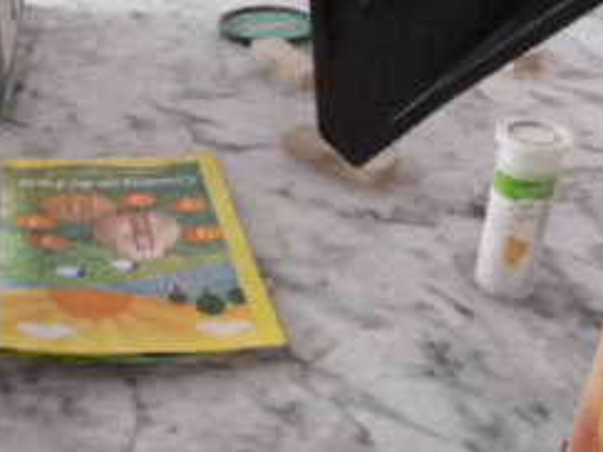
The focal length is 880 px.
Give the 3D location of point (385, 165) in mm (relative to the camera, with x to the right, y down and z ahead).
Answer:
(49, -35, 538)

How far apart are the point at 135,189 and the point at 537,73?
35.8 cm

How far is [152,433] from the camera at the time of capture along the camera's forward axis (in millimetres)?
358

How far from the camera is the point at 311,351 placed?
1.344 ft

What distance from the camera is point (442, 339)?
42.4 centimetres

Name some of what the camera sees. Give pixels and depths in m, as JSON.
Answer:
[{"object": "book", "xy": [187, 259], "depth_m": 0.452}]

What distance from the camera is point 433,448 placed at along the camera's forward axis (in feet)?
1.191

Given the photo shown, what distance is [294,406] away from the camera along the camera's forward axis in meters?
0.378

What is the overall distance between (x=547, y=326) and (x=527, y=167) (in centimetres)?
8.1

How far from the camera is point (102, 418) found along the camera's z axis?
363 millimetres

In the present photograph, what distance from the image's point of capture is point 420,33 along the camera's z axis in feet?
0.556

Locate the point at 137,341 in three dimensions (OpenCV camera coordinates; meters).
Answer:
(-0.075, 0.052, 0.388)

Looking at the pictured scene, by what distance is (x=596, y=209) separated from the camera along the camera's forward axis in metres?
0.537
